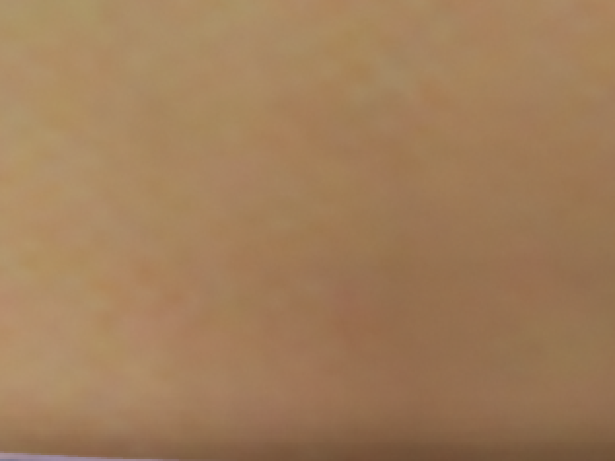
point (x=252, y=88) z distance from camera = 9 cm
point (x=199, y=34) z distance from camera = 9 cm
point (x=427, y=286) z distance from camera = 9 cm
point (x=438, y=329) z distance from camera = 9 cm
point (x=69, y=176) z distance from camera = 9 cm
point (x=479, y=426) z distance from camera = 9 cm
